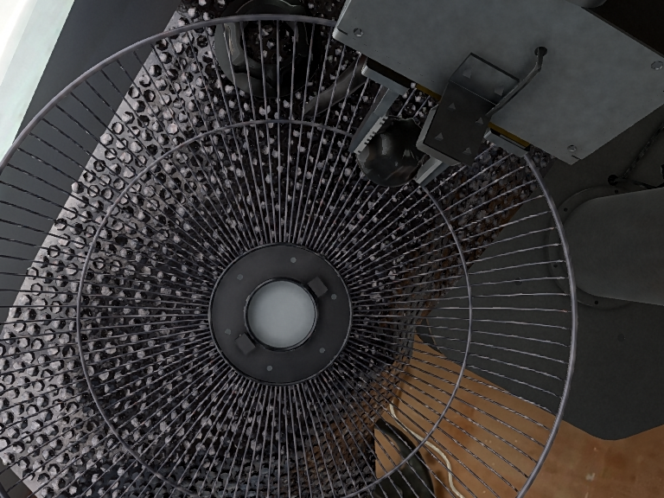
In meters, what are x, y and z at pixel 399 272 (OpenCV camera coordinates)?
(0.054, 0.019, 0.445)

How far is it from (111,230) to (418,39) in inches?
10.76

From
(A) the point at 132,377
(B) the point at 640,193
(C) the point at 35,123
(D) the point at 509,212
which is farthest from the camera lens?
(B) the point at 640,193

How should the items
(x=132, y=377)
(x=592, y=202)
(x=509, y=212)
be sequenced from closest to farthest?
(x=132, y=377) → (x=509, y=212) → (x=592, y=202)

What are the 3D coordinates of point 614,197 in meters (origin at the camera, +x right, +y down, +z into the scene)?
(0.409, -0.075, 0.797)

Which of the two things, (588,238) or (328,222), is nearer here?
(328,222)

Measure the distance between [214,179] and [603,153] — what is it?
70.4cm

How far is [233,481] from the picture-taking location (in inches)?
17.91

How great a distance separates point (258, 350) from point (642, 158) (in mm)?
760

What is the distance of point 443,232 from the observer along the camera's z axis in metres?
0.493

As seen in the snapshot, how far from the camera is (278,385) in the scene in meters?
0.435

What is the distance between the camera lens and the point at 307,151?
1.462 ft

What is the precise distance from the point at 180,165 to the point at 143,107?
0.054 metres

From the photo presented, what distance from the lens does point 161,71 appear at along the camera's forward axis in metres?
0.439

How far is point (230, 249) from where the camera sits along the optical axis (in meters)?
0.435

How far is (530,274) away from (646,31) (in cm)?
68.0

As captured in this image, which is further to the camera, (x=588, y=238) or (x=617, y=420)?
(x=617, y=420)

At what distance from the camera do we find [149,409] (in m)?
0.434

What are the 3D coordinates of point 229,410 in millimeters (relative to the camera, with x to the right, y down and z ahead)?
(-81, 127, 433)

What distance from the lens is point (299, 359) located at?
439mm

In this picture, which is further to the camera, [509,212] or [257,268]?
[509,212]

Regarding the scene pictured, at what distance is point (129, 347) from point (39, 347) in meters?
0.067

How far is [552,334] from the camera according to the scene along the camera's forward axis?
878 mm
